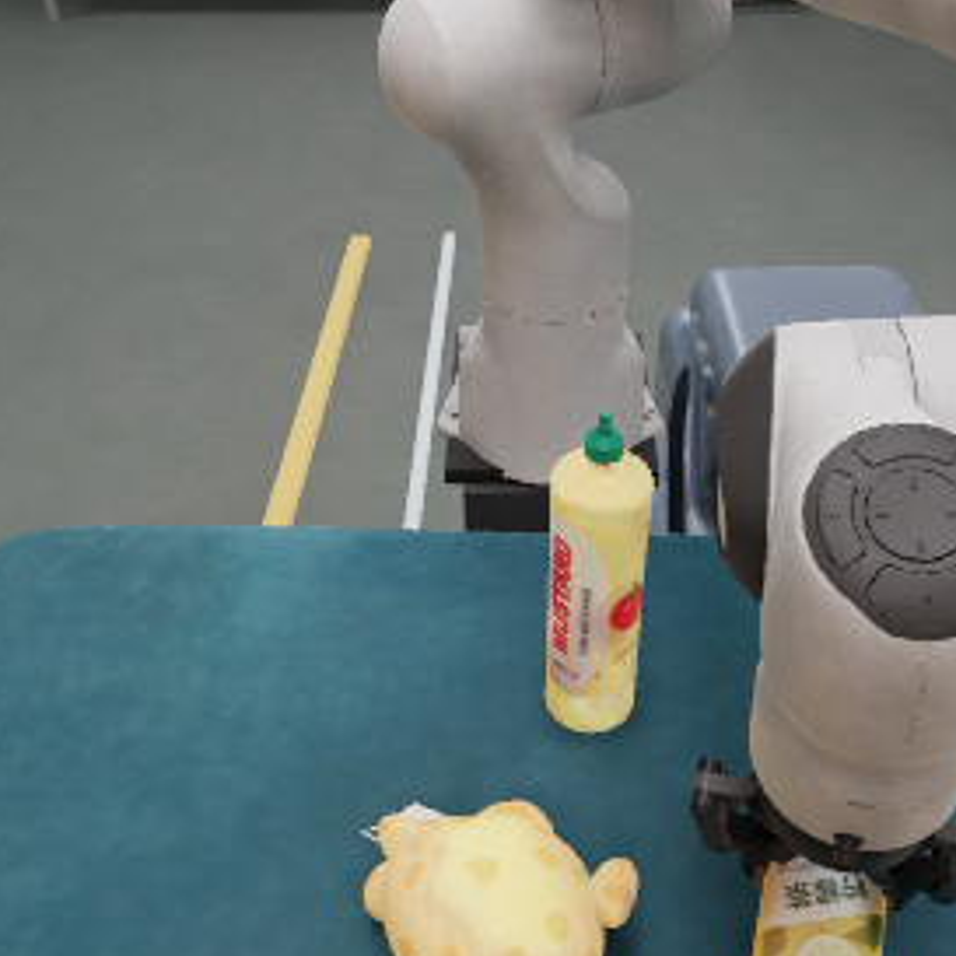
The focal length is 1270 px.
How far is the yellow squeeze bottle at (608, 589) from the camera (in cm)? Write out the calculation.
True span ≈ 5.3 cm
Opposite edges: (550, 588), (640, 591)
Span in pixels = √((640 - 550)² + (591 - 588)²) = 90 px
Depth = focal length × true span / span in pixels = 1270 × 5.3 / 90 = 74.8 cm
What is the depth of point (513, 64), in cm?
78.9
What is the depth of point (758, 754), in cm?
51.4
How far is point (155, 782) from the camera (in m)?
0.79
